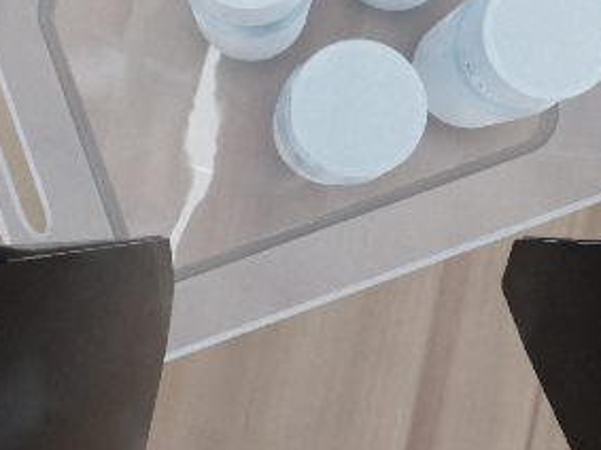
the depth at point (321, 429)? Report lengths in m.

That's 0.265 metres.

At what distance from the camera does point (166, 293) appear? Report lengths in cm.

Roughly 11.0 centimetres.

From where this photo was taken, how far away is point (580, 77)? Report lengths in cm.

Point (580, 77) sits about 18.6 centimetres away.

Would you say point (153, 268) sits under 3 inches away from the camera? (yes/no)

No

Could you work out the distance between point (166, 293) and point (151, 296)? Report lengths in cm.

That's roughly 1.4 centimetres.

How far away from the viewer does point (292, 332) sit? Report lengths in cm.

About 26.2 centimetres from the camera.

